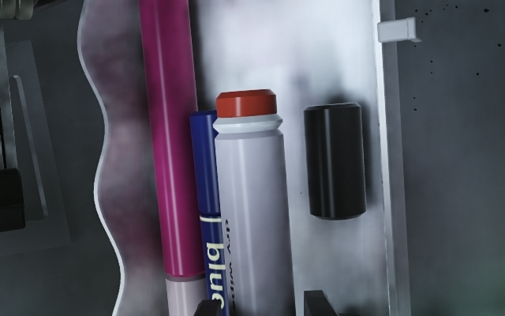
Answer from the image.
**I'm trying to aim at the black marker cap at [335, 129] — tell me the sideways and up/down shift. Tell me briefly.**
Adjust 19 millimetres to the right and 40 millimetres up.

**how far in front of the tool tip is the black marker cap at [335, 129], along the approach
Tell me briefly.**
Approx. 30 millimetres.

